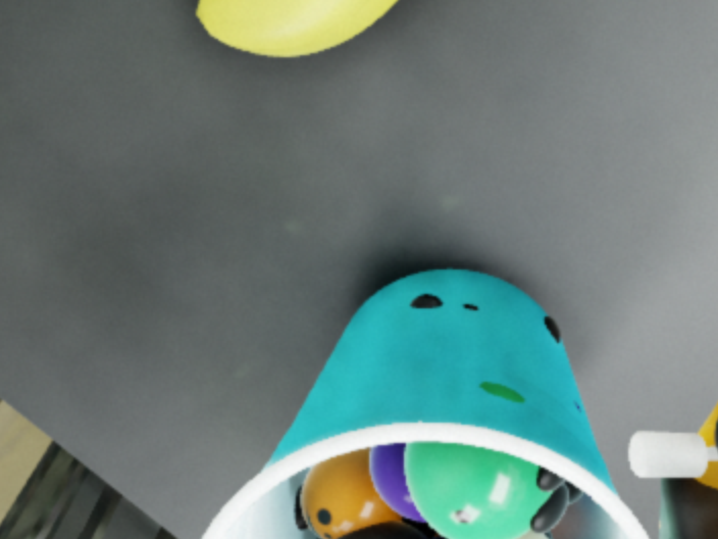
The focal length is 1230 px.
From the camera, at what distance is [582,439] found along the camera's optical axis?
258 millimetres

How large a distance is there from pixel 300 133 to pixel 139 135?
0.040 meters

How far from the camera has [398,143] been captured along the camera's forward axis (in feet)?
1.069

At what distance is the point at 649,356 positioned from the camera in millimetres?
342

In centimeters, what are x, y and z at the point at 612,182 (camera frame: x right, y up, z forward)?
(6.6, 2.3, 32.3)

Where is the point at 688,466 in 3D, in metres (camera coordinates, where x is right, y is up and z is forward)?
(0.040, -0.024, 0.146)

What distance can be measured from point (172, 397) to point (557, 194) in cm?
12.3

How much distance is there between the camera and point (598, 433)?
353 millimetres

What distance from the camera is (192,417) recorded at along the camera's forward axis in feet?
1.199

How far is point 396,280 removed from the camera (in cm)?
34.1

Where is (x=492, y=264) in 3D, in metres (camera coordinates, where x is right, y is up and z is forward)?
(0.036, 0.002, 0.336)

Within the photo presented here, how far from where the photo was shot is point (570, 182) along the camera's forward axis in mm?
324

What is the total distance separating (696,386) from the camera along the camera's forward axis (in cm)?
34.4

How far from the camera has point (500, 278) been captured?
337mm
